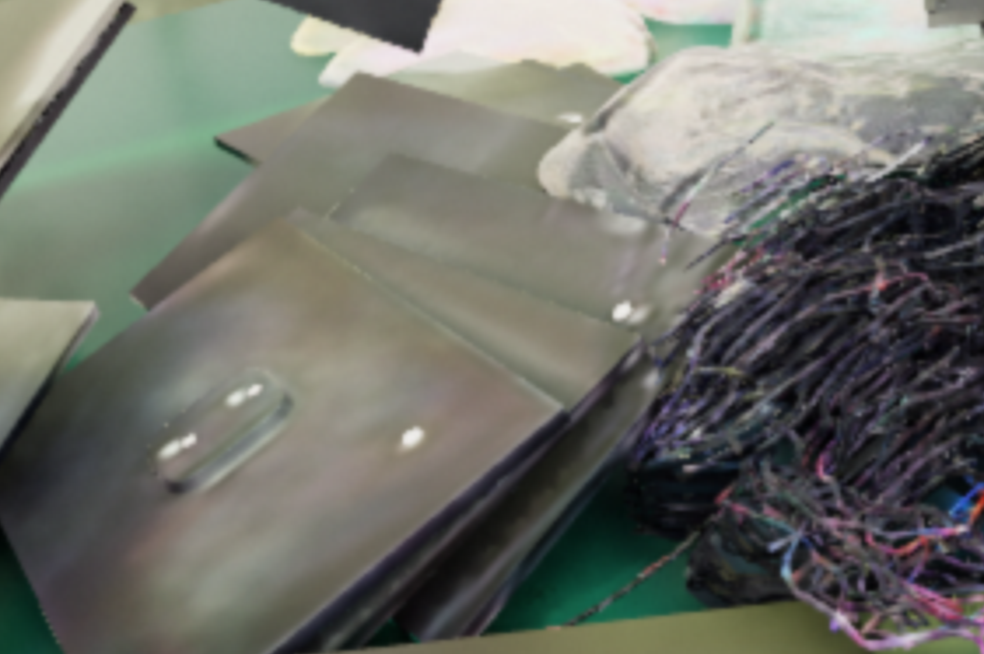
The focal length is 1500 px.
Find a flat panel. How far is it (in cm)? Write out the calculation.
Location: (379, 417)
Opposite edges: (49, 623), (419, 311)
Apparent size = √((419 − 49)² + (623 − 311)²) = 484 px
Real size ≈ 24.8 cm
Distance from the camera = focal length × real size ÷ apparent size = 1500 × 24.8 ÷ 484 = 76.9 cm
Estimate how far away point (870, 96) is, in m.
0.838
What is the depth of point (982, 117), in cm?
80.4
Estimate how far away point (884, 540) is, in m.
0.599
